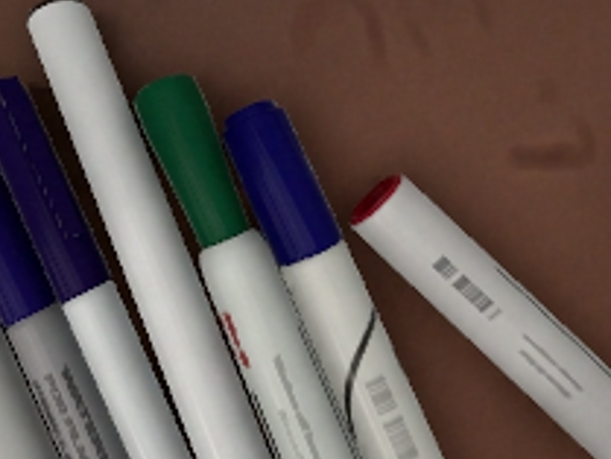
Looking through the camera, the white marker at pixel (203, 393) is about 0.09 m away.
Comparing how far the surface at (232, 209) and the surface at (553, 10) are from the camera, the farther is the surface at (553, 10).
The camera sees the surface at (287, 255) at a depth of 0.09 m.
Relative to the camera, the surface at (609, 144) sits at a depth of 0.13 m.
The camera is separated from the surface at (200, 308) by 0.09 m.
